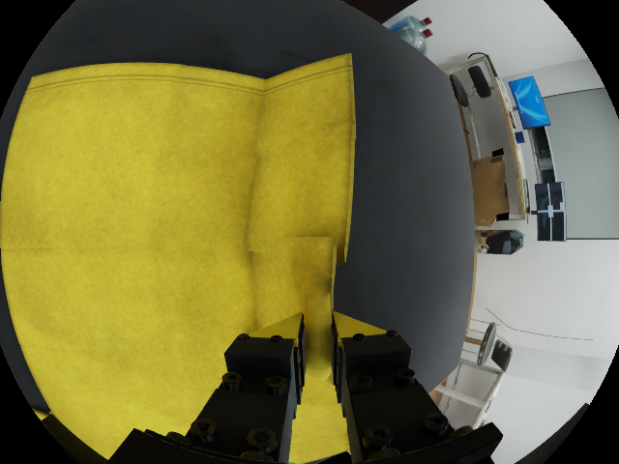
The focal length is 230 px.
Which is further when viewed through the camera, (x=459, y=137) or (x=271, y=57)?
(x=459, y=137)

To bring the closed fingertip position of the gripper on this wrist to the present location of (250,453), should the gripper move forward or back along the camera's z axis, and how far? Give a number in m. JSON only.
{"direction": "back", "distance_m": 0.080}

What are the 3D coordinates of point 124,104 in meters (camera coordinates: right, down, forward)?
(-0.131, -0.090, 0.105)

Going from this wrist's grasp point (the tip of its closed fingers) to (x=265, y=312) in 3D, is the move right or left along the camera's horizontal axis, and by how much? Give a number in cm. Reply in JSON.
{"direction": "left", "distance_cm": 3.5}

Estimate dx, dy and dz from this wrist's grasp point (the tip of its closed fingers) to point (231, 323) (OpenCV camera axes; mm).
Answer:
(-60, 17, 46)

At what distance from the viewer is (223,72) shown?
5.57 inches

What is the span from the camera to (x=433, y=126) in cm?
31.2

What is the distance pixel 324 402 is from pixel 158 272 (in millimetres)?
162

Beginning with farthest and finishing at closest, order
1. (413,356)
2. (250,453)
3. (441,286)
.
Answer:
(441,286)
(413,356)
(250,453)

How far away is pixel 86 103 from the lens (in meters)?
0.087

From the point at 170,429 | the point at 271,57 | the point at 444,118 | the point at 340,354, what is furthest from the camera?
the point at 444,118

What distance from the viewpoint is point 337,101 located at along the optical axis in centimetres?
12.9

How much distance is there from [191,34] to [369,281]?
29.8 cm

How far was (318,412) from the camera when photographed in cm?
16.0

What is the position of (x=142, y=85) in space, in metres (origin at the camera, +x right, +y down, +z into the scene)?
(-0.123, -0.108, 0.110)

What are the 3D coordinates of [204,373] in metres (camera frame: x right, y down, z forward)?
(-0.079, 0.106, 0.134)

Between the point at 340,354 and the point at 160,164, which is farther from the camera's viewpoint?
the point at 160,164

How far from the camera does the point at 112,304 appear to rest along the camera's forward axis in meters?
0.105

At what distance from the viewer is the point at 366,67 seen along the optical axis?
0.232 meters

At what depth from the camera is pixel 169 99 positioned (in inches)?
4.83

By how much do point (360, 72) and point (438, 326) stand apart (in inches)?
15.60

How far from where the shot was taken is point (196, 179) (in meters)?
0.137

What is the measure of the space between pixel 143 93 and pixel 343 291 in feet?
0.782

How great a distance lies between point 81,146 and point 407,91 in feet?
1.282

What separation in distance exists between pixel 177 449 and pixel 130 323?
0.142 meters

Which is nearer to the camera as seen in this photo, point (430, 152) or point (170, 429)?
point (170, 429)

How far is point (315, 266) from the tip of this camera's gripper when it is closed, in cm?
3.3
